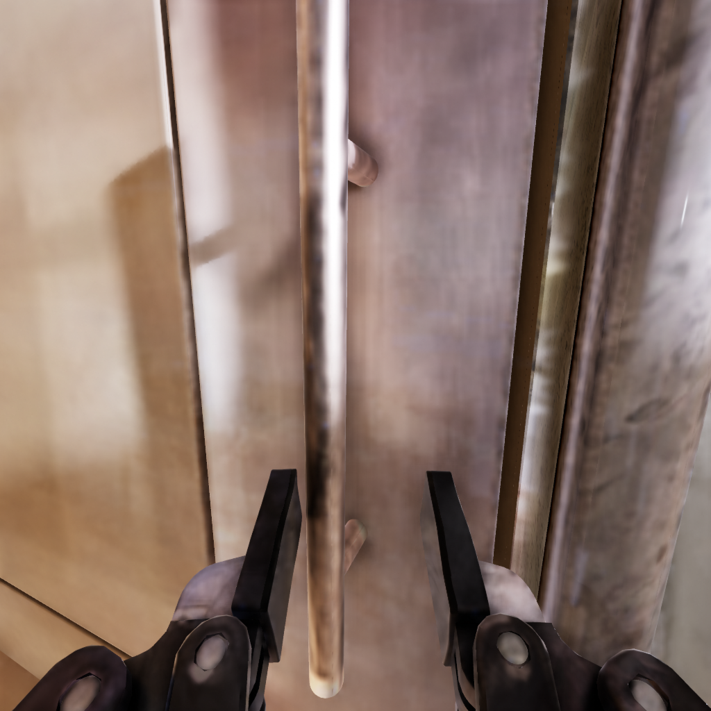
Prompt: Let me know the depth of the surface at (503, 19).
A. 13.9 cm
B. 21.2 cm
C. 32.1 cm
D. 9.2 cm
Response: D. 9.2 cm

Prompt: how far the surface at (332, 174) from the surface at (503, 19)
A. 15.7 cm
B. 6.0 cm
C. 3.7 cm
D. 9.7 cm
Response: B. 6.0 cm

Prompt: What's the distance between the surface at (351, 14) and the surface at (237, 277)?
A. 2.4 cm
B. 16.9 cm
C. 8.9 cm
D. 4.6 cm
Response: C. 8.9 cm

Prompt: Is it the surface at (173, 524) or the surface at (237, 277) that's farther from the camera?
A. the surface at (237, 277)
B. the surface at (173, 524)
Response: B. the surface at (173, 524)

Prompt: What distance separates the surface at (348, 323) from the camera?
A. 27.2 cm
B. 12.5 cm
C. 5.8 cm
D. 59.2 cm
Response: B. 12.5 cm

